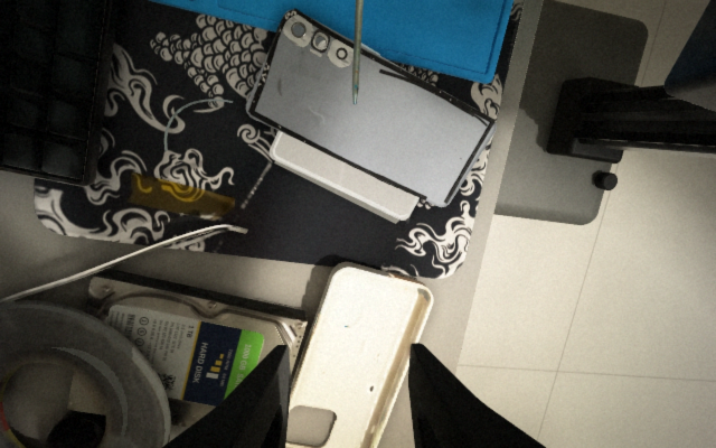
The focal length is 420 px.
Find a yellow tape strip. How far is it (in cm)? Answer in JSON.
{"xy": [219, 205], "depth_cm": 29.0}
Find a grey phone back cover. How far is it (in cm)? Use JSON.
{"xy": [424, 136], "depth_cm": 28.8}
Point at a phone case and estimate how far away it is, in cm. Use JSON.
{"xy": [344, 360], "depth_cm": 32.9}
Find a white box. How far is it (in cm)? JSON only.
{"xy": [339, 175], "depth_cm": 28.9}
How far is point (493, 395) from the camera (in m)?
1.323
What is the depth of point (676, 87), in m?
0.125
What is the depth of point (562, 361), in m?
1.331
